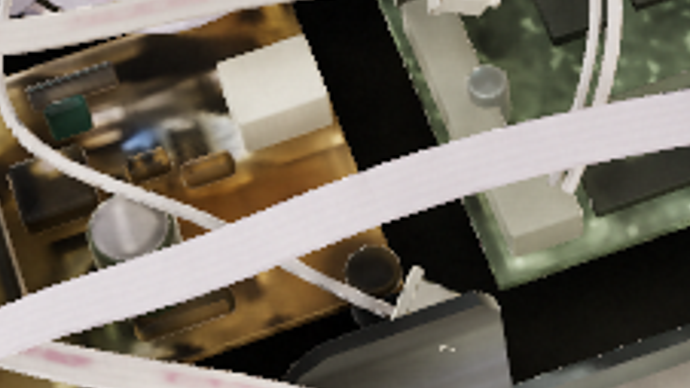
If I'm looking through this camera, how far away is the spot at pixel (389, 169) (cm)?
24.3 cm
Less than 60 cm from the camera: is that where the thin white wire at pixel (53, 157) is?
Yes
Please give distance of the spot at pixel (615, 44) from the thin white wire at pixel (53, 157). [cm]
5.9 cm
